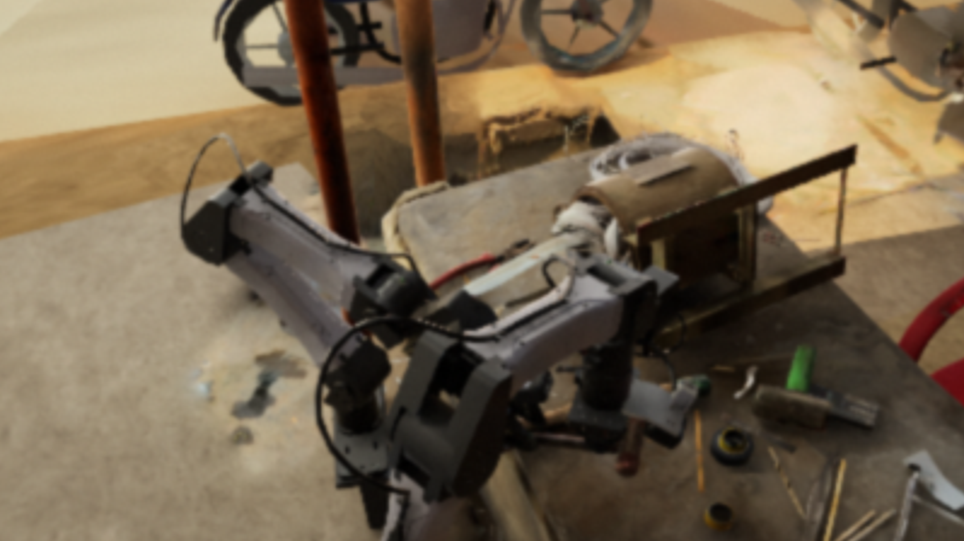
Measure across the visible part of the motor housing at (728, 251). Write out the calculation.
Physical span: about 27.1 cm
Endpoints: (688, 150), (753, 313)
Span in the image = sqrt((753 - 688)^2 + (313 - 150)^2) = 175 px
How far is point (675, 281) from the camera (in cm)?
94.3
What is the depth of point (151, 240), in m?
2.017
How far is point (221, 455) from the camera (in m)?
1.566
